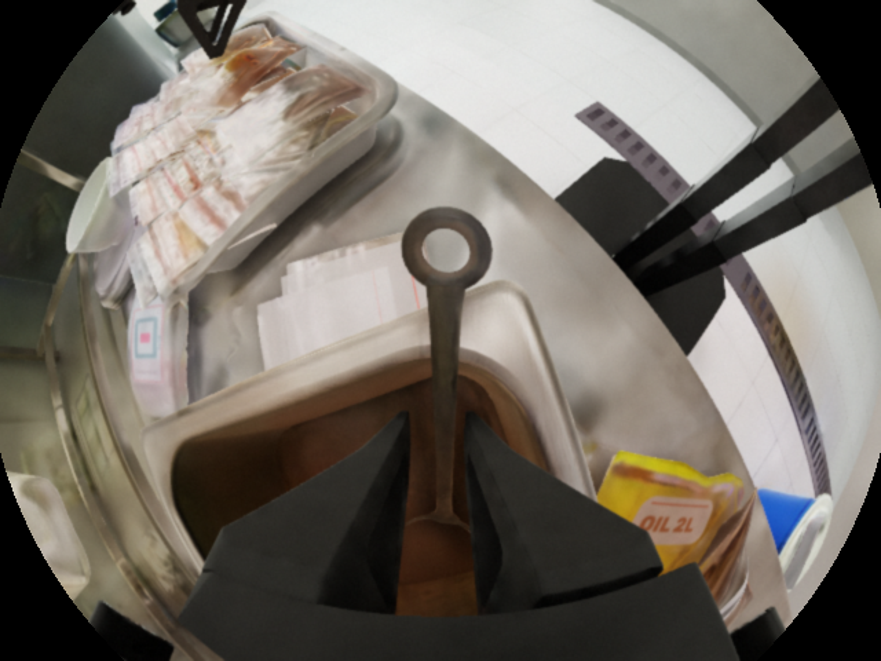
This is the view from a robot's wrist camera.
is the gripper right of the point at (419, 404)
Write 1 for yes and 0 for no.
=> 1
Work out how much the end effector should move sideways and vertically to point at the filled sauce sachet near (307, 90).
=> It needs 9.4 centimeters left and 16.5 centimeters up.
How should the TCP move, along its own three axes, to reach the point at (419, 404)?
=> The gripper should go 1.0 centimeters left, 2.8 centimeters down and 5.0 centimeters forward.
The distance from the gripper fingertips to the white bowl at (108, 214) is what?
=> About 36.1 centimeters straight-line.
